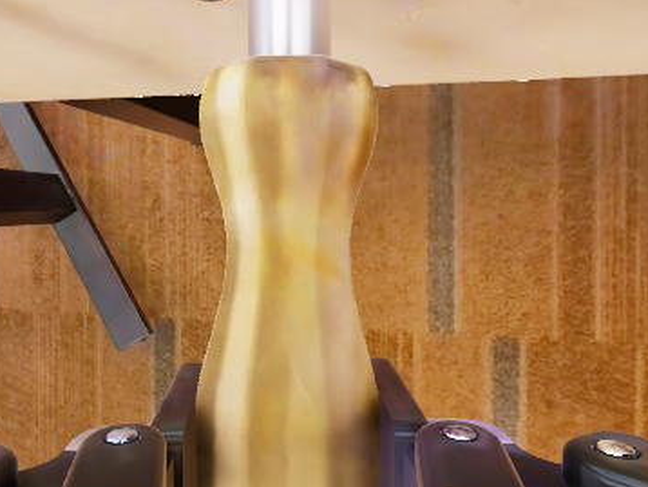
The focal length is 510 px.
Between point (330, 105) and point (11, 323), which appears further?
point (11, 323)

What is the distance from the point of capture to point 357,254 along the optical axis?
90.8cm

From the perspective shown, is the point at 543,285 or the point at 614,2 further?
the point at 543,285

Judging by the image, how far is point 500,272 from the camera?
0.884 metres

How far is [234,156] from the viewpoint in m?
0.085

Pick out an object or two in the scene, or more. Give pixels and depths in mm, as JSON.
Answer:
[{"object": "foosball rod handle", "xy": [283, 143], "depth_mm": 82}]

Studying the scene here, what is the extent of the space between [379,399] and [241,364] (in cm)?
2.6

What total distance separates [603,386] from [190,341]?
70.3cm

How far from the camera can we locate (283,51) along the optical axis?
88mm

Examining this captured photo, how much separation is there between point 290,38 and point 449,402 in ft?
2.967

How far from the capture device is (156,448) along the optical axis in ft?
0.226

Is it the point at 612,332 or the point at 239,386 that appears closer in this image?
the point at 239,386

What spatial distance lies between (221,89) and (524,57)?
0.810 feet

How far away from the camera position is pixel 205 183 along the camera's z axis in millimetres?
929

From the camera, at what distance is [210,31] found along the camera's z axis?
22.9cm

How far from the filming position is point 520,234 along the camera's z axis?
0.875m

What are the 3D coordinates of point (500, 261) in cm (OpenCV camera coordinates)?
(29.0, 2.8, 88.2)

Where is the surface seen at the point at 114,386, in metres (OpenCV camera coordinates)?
(-0.409, 0.278, 0.983)
